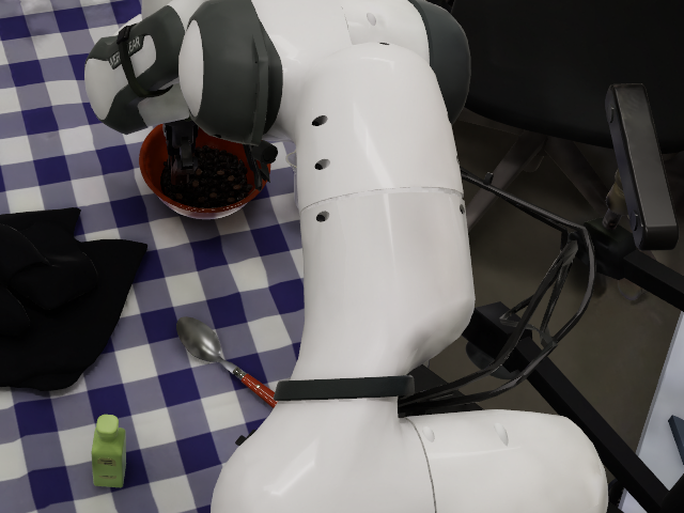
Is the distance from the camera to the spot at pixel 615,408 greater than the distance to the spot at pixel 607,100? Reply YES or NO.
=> YES.
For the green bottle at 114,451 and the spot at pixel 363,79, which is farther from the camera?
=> green bottle at 114,451
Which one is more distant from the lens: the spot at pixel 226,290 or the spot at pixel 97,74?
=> spot at pixel 226,290
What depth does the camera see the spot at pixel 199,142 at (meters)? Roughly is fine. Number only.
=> 1.6
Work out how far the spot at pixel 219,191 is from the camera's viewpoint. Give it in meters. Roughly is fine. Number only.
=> 1.6
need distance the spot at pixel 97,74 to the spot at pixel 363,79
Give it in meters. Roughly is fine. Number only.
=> 0.5
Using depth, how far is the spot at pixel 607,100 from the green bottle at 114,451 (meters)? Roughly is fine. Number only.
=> 0.6
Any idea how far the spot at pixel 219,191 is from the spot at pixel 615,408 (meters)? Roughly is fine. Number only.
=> 1.1
